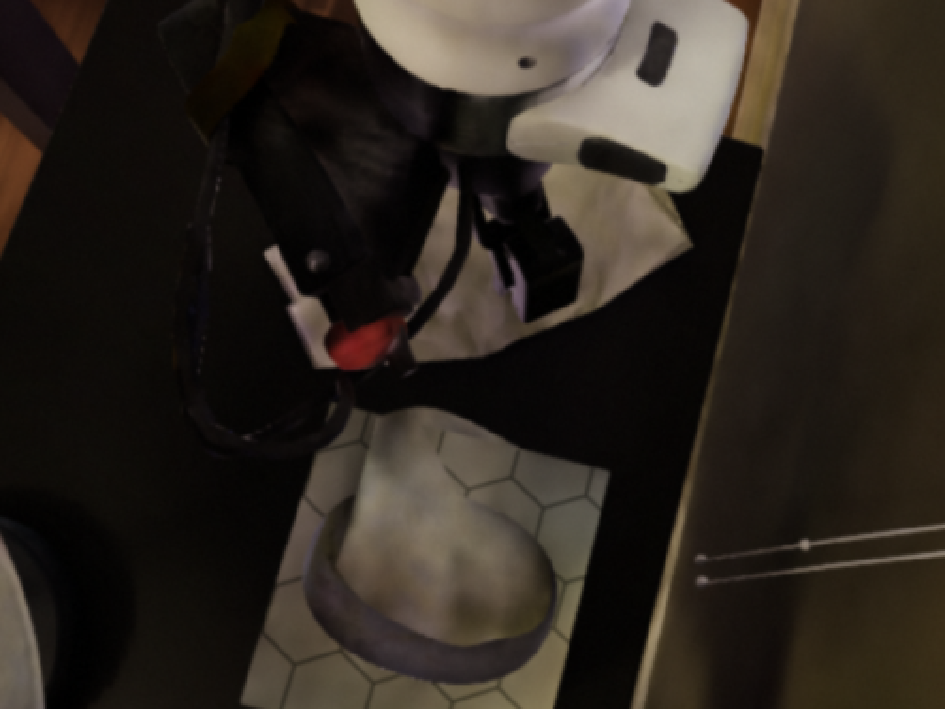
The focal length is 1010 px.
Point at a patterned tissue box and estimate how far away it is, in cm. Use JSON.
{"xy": [383, 559], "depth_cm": 36.0}
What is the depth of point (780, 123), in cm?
112.1
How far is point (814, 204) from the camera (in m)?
0.872
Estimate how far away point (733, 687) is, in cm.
73.2
